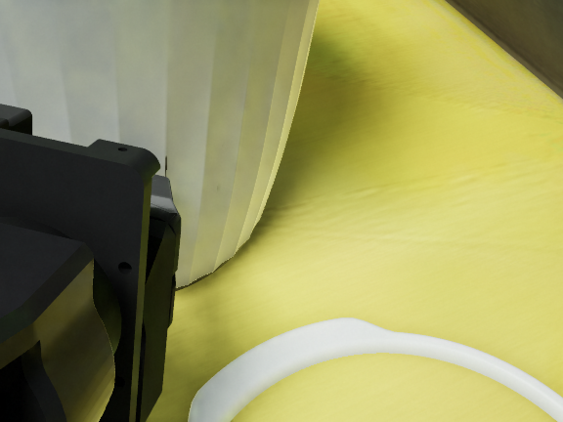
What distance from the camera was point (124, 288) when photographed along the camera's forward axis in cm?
19.9

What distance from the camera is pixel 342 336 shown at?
37.4cm

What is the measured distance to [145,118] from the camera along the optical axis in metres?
0.28

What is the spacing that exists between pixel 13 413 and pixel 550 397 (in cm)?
28.9

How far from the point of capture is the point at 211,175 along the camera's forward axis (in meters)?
0.32

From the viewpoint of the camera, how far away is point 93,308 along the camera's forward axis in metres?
0.18

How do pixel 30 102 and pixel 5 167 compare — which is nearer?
pixel 5 167

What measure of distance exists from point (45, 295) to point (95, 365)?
1.14 inches

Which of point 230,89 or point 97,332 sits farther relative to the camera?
point 230,89

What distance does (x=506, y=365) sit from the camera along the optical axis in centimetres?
37.4

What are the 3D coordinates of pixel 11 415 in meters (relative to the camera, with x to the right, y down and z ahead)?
(-0.060, 0.046, 0.158)

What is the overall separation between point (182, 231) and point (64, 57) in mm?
117

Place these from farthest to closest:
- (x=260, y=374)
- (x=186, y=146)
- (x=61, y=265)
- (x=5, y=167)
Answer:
(x=260, y=374) > (x=186, y=146) > (x=5, y=167) > (x=61, y=265)

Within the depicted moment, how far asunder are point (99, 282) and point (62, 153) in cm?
3.7

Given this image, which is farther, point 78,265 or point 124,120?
point 124,120

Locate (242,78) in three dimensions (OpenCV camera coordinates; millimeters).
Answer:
(-16, -53, 287)

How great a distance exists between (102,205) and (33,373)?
0.170ft

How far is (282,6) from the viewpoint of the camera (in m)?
0.28

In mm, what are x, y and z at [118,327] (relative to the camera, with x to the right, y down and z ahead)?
(-46, 33, 203)

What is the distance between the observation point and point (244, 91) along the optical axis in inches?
11.56

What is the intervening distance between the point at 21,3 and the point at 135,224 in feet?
0.30

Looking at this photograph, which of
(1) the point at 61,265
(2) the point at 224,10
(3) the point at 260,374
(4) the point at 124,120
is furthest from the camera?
(3) the point at 260,374

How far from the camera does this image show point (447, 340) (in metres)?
0.38
